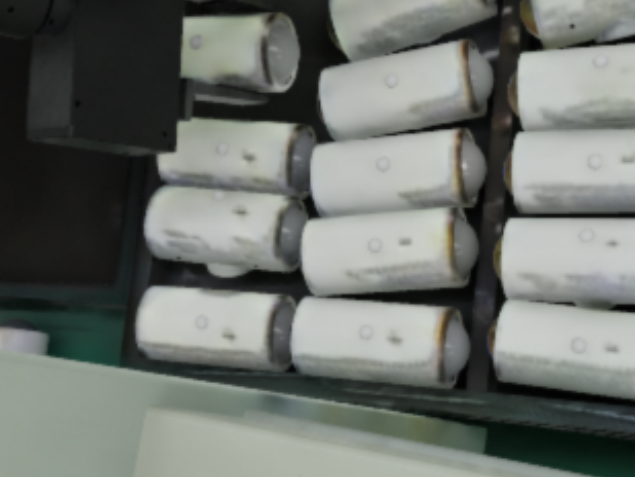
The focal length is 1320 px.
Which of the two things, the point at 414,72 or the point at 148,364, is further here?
the point at 148,364

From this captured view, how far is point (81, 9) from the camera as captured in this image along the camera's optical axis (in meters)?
0.758

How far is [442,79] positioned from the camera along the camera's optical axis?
86.9cm

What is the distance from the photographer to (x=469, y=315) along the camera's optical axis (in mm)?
890

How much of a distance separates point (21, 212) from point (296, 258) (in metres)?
0.316

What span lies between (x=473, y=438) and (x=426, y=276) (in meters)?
0.134

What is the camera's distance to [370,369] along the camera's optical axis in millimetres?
857

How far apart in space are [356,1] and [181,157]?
0.163 metres

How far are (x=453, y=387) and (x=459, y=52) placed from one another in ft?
0.726

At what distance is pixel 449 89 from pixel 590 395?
0.713ft

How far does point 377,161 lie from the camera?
871 millimetres

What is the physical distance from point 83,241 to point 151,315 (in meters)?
0.201

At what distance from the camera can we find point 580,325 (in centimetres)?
81.1

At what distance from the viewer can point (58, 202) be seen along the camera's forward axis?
110.5 cm

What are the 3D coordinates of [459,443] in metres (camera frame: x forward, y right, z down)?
(0.885, 0.094, 0.136)

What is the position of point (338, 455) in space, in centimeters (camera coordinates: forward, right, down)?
(44.6, 0.7, 7.3)

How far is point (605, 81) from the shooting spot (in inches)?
32.51

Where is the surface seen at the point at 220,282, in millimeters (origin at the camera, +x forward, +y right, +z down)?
(959, -70, 32)

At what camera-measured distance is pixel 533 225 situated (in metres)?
0.833
